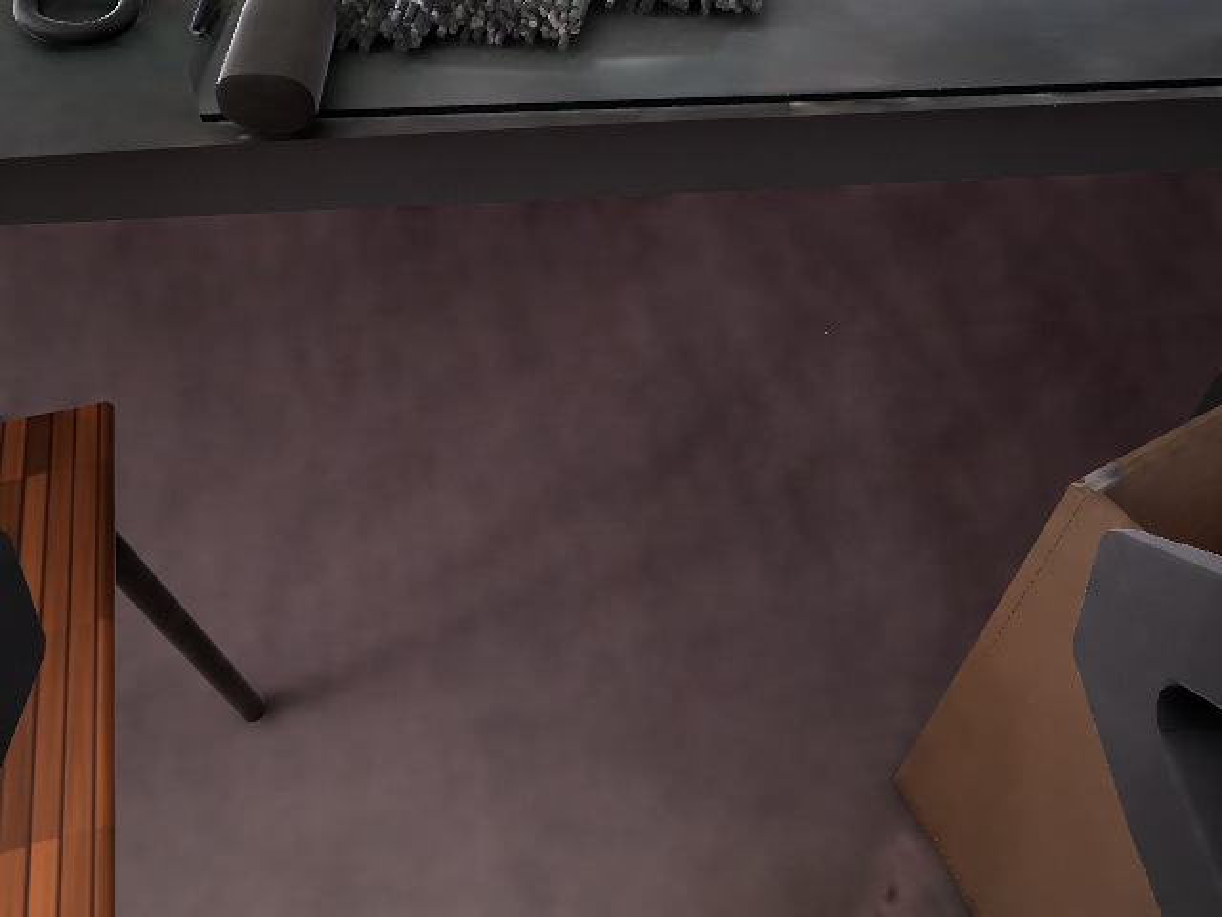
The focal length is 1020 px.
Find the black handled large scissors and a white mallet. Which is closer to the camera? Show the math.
Black handled large scissors: at (83, 35), depth ≈ 45.9 cm
White mallet: at (277, 62), depth ≈ 40.0 cm
Comparison: 40.0 < 45.9
Closer: white mallet
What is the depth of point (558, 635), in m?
1.132
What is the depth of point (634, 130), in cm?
49.3
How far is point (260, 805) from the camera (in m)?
1.013
